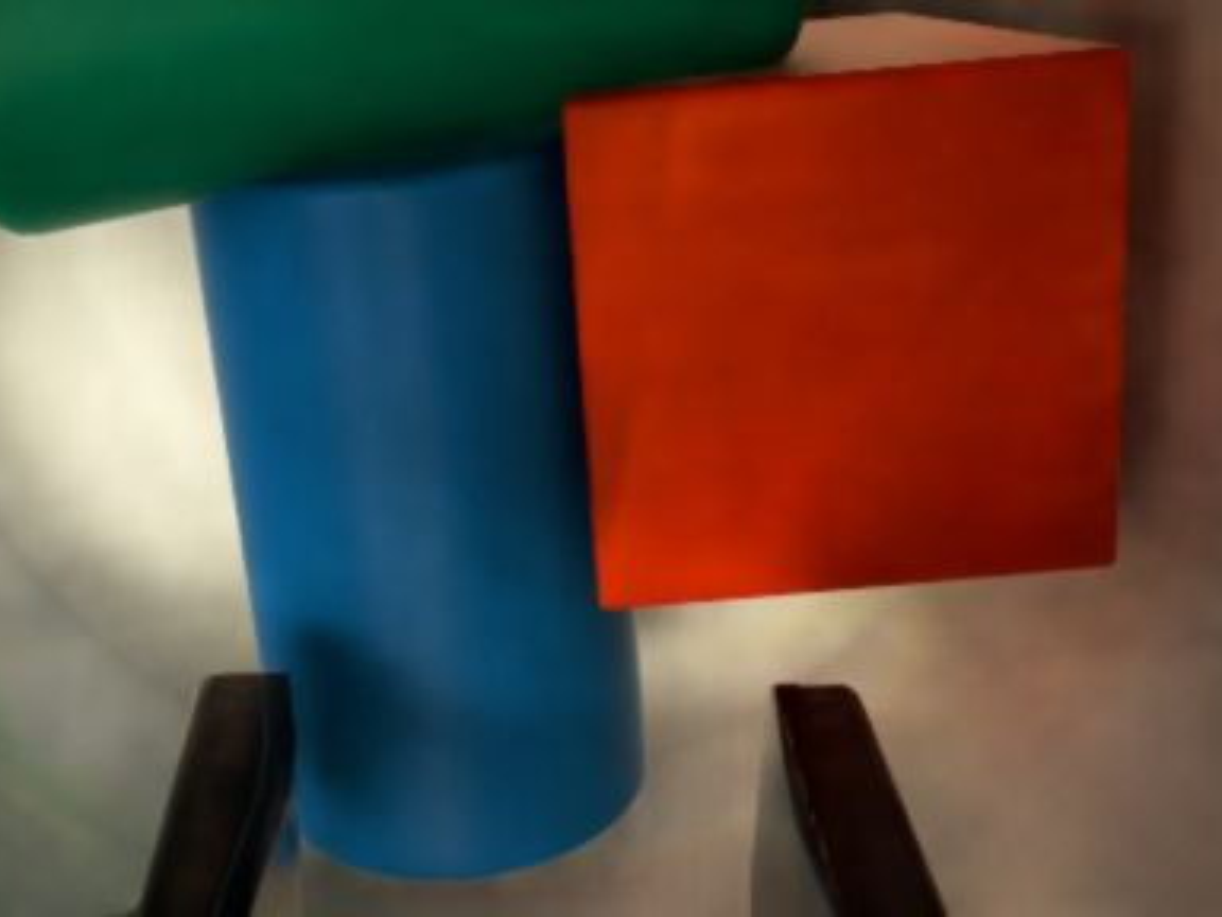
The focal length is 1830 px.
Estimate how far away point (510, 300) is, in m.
0.132
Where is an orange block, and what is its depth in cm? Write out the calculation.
Pixel: (797, 329)
Opposite edges: (840, 19), (882, 585)
Apparent size = √((882 − 840)² + (585 − 19)²) = 568 px
Real size ≈ 4.5 cm
Depth = focal length × real size ÷ apparent size = 1830 × 4.5 ÷ 568 = 14.5 cm
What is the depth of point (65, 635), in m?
0.169
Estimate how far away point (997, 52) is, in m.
0.130
